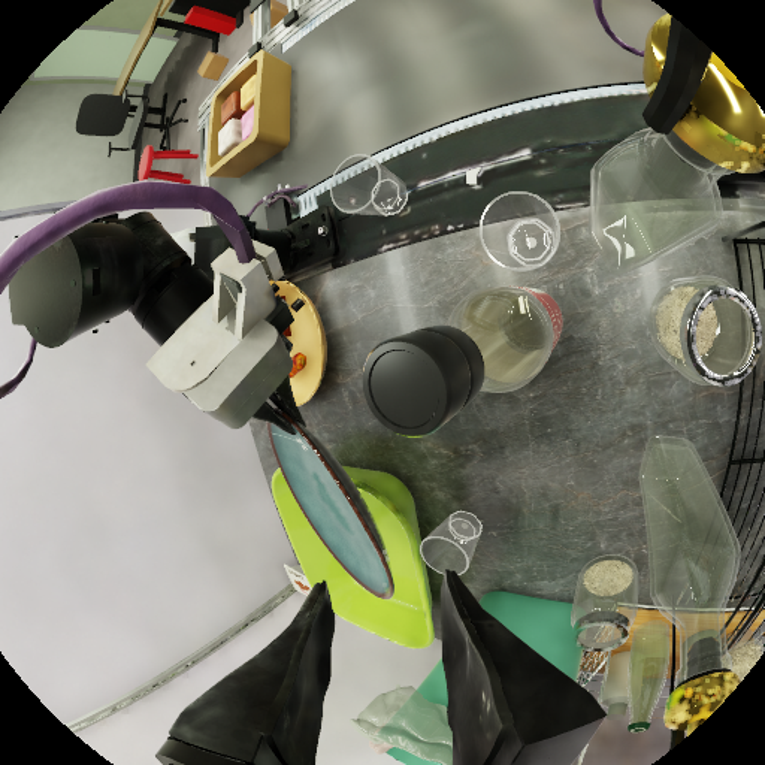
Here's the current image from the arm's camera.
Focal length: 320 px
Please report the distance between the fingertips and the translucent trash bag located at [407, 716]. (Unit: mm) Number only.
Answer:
279
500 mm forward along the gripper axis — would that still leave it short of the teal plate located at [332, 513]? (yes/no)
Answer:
no
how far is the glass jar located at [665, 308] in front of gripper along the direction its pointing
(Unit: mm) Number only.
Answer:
59
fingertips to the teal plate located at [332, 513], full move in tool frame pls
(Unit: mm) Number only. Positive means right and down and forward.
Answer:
(-57, 47, 231)
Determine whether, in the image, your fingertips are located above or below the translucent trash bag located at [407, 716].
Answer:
above
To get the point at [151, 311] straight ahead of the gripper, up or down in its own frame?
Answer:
up
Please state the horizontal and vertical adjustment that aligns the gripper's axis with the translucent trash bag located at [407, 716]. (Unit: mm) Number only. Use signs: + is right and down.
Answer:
(24, 254)
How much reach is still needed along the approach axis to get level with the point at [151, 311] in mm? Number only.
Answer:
49
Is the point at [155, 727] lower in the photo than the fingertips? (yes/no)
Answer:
yes
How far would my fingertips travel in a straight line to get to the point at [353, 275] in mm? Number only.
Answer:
372
